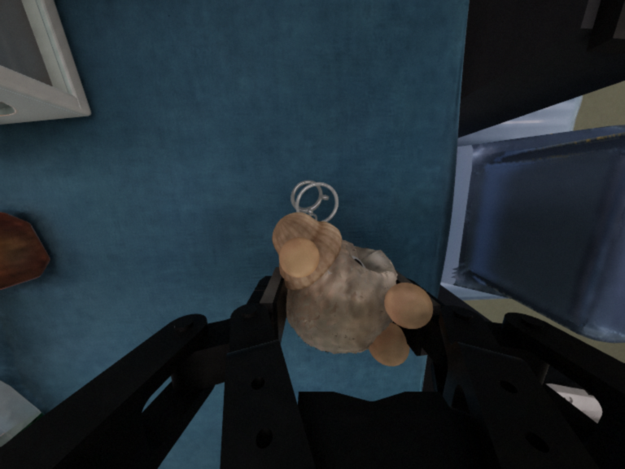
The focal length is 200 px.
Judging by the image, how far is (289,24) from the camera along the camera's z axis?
0.148 meters

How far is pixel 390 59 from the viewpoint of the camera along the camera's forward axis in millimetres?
154

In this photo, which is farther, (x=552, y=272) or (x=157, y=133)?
(x=552, y=272)

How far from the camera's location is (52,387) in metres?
0.218

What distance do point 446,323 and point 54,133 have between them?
0.969 feet

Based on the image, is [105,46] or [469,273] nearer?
[105,46]

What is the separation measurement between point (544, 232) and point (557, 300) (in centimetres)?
7.7

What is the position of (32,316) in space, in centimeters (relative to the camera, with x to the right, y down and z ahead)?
(-28.4, 8.3, 19.8)

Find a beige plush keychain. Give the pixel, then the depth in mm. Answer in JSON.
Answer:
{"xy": [333, 286], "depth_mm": 81}

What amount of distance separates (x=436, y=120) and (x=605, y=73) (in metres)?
0.224

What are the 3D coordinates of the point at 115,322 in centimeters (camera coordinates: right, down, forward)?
(-20.3, 9.0, 20.2)

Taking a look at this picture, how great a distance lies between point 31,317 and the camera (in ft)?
0.652

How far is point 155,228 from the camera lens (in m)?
0.181

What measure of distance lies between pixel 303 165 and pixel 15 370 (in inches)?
14.90

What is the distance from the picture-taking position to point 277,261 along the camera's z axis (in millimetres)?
190

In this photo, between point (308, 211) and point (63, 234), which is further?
point (63, 234)

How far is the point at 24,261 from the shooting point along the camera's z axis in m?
0.166

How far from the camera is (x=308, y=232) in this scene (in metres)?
0.085
